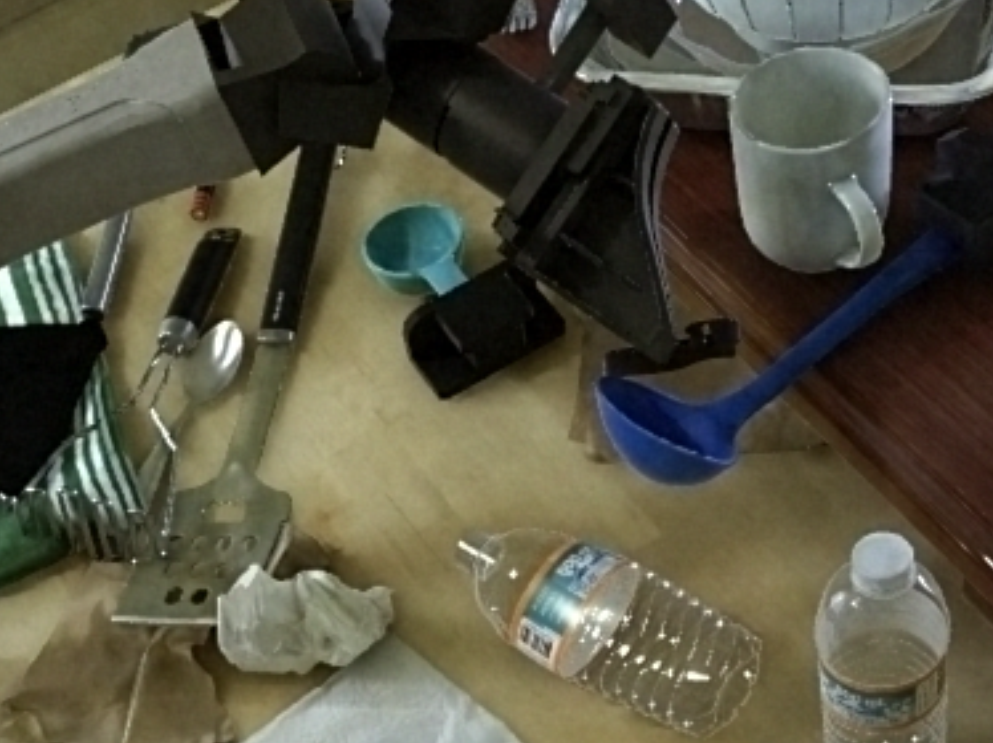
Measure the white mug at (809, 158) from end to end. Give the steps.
Actual size ≈ 11.7 cm
Edge pixels: (809, 48), (809, 272)
Size in pixels = 272 − 48 = 224 px
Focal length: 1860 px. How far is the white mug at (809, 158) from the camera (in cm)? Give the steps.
Distance from the camera = focal length × actual size / size in pixels = 1860 × 11.7 / 224 = 97.2 cm
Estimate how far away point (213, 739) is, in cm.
109.0
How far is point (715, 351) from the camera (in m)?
0.896
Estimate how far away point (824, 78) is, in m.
0.990
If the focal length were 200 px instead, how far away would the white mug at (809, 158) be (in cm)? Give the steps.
Distance from the camera = focal length × actual size / size in pixels = 200 × 11.7 / 224 = 10.4 cm
